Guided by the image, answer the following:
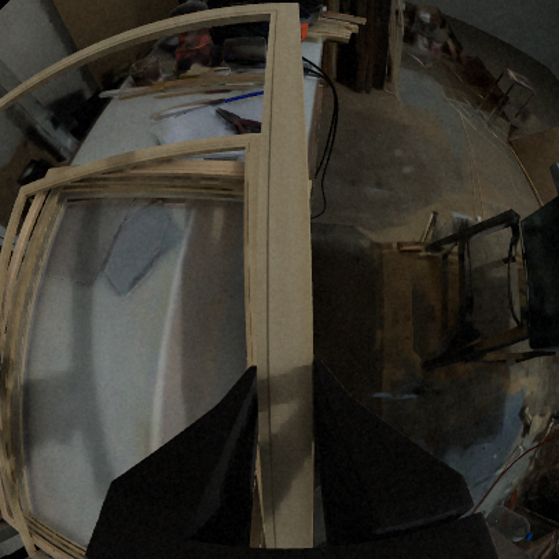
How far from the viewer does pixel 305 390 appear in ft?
0.328

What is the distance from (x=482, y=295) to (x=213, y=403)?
1429mm

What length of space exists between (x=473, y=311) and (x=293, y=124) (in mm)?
1427

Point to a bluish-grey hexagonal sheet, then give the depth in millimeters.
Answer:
[131,238], 352 millimeters

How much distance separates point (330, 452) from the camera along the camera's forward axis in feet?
0.266

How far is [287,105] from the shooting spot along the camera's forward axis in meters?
0.124

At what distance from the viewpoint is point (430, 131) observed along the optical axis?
1459 mm

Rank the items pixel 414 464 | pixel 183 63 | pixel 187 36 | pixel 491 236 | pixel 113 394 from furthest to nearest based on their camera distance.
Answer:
pixel 491 236
pixel 183 63
pixel 187 36
pixel 113 394
pixel 414 464

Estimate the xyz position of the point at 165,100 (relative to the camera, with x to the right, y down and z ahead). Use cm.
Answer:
(-22.9, -35.2, 44.1)

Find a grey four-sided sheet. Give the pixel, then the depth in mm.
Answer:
(91,219), 364 mm

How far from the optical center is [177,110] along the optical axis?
1.366ft

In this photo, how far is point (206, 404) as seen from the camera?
0.293m

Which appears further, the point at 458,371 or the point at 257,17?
the point at 458,371

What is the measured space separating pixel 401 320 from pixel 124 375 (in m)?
1.129

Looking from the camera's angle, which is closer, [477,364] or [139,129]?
[139,129]

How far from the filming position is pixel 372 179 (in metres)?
1.344

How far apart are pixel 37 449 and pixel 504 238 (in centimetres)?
205.1

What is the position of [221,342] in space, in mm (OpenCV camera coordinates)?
(-67, 73, 313)

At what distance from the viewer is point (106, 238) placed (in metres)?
0.353
